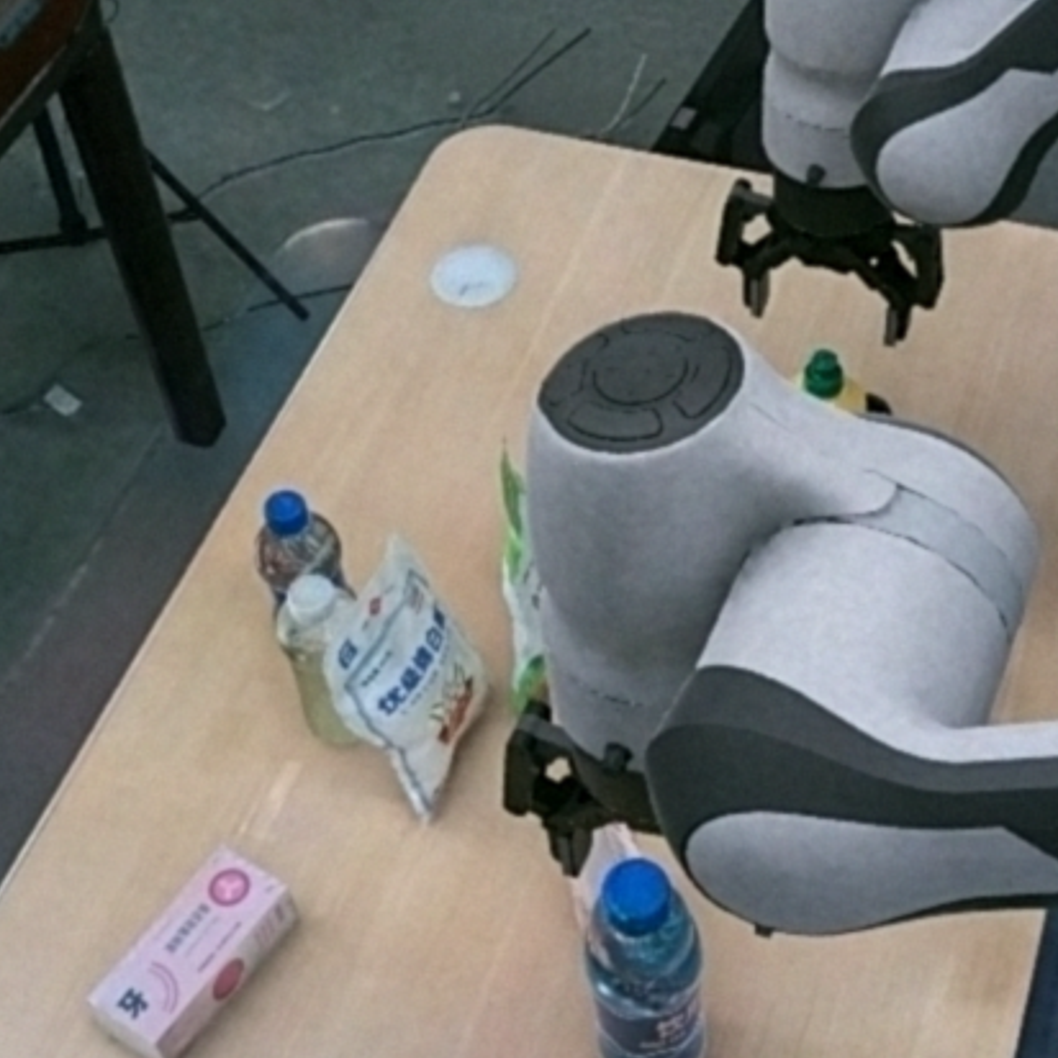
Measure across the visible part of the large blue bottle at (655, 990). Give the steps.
True size ~ 6.5 cm
Edge pixels: (593, 997), (700, 986)
Apparent size = sqrt((700 - 593)**2 + (997 - 986)**2) = 108 px
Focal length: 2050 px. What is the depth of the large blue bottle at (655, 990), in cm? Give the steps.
Distance from the camera = focal length * true size / apparent size = 2050 * 6.5 / 108 = 123.4 cm
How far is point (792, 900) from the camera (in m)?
0.631
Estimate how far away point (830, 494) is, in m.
0.673
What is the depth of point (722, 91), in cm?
253.4
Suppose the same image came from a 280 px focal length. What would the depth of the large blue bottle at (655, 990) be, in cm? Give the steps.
Distance from the camera = focal length * true size / apparent size = 280 * 6.5 / 108 = 16.9 cm
